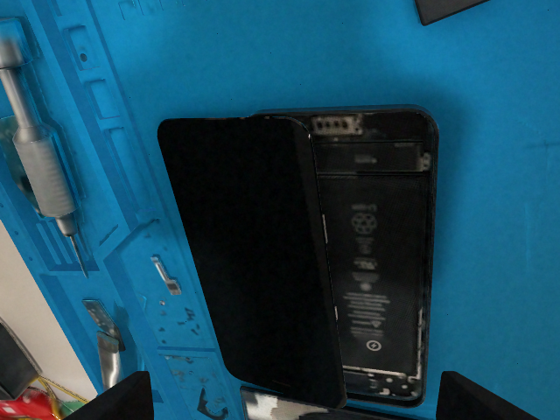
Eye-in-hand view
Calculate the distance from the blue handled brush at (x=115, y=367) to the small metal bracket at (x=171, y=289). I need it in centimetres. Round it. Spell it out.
Four centimetres.
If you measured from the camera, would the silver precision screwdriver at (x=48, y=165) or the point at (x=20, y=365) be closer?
The silver precision screwdriver at (x=48, y=165).
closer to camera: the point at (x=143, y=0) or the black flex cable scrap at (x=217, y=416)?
The point at (x=143, y=0).
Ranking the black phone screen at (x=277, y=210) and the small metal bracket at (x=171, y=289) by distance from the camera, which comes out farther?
The small metal bracket.
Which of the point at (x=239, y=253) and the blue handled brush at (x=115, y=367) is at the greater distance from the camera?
The blue handled brush at (x=115, y=367).
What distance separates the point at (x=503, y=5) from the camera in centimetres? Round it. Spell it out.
Thirteen centimetres.
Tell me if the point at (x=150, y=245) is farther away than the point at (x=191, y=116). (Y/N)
Y.
